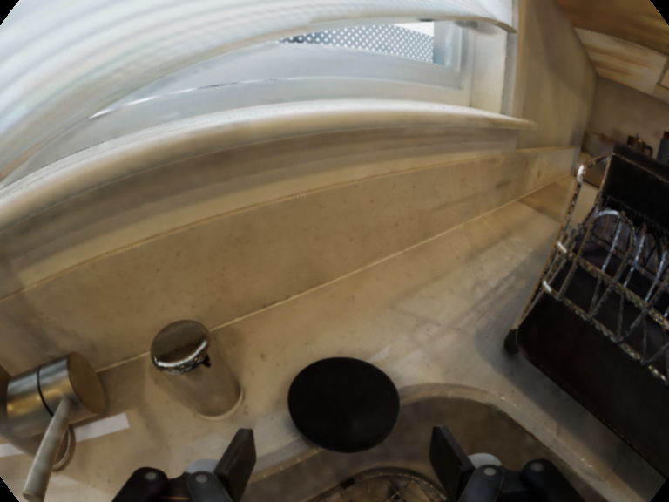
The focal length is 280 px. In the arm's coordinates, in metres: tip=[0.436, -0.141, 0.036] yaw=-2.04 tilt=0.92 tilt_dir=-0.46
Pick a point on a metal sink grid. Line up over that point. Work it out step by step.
Metal sink grid: at (343, 486)
Where the gripper would land: (342, 446)
Offset right in the image: about 0.006 m
Offset up in the image: about 0.001 m
Image right, in the arm's axes = (cos(yaw), sin(yaw)) = (cos(-2.04), sin(-2.04)) = (-0.452, -0.892)
Image up, in the arm's axes = (-sin(yaw), cos(yaw)) = (0.892, -0.452)
Move = offset right * image right + offset up * image up = 0.006 * (-0.452, -0.892) + 0.001 * (0.892, -0.452) = (-0.002, -0.006) m
New position = tip + move = (0.436, -0.141) + (-0.002, -0.006) = (0.434, -0.147) m
Length of the move = sqrt((-0.002)^2 + (-0.006)^2) = 0.006 m
Lined up to begin with (within 0.02 m)? 0.006 < 0.02, so yes
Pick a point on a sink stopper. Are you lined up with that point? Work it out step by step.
Sink stopper: at (368, 413)
Where the gripper would land: (342, 446)
Offset right in the image: about 0.016 m
Offset up in the image: about 0.019 m
Image right, in the arm's axes = (cos(yaw), sin(yaw)) = (cos(-2.04), sin(-2.04)) = (-0.452, -0.892)
Image up, in the arm's axes = (-sin(yaw), cos(yaw)) = (0.892, -0.452)
Move = offset right * image right + offset up * image up = 0.016 * (-0.452, -0.892) + 0.019 * (0.892, -0.452) = (0.010, -0.023) m
New position = tip + move = (0.436, -0.141) + (0.010, -0.023) = (0.446, -0.164) m
Length of the move = sqrt(0.010^2 + (-0.023)^2) = 0.025 m
Lined up (within 0.02 m)? 0.025 >= 0.02, so no
